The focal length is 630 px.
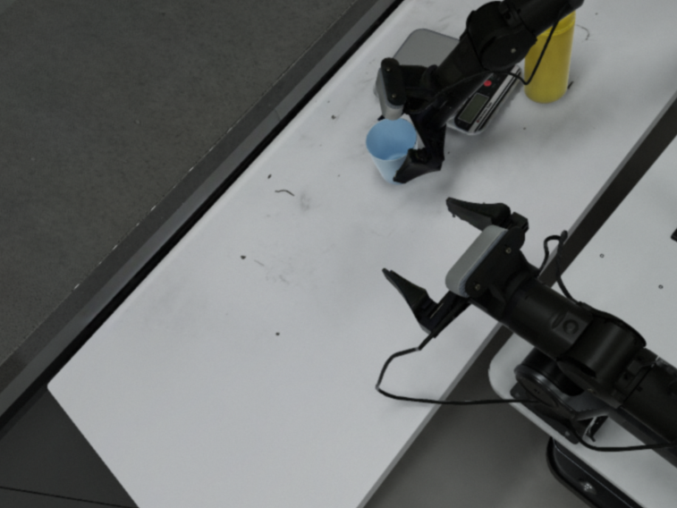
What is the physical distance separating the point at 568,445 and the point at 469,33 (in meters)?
0.51

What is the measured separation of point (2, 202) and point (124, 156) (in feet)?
0.70

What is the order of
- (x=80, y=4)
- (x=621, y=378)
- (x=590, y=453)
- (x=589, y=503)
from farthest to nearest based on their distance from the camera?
1. (x=589, y=503)
2. (x=80, y=4)
3. (x=590, y=453)
4. (x=621, y=378)

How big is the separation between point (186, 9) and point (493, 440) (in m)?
1.13

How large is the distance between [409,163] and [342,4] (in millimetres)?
348

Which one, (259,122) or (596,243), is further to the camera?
(259,122)

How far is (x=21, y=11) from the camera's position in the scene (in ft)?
3.99

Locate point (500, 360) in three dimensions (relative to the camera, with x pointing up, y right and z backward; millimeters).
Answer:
(-137, 208, -806)

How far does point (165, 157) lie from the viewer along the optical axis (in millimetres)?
961

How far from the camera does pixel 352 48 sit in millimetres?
1125

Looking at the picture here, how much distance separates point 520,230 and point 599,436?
12.57 inches

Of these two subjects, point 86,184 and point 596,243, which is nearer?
point 596,243

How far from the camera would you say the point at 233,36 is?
41.09 inches

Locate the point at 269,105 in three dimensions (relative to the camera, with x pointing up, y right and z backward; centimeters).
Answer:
(23.5, -10.8, -99.1)

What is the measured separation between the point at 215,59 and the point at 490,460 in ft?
3.46

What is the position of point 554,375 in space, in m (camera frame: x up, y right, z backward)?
(-0.120, 0.213, -0.621)

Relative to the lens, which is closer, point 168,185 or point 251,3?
point 168,185

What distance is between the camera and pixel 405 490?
4.812 ft

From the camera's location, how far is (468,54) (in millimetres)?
752

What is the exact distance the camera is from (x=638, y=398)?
53.9 cm

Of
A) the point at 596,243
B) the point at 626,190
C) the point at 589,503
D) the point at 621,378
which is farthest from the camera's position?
the point at 626,190

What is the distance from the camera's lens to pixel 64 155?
39.97 inches

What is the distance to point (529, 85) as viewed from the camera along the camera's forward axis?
3.075 ft
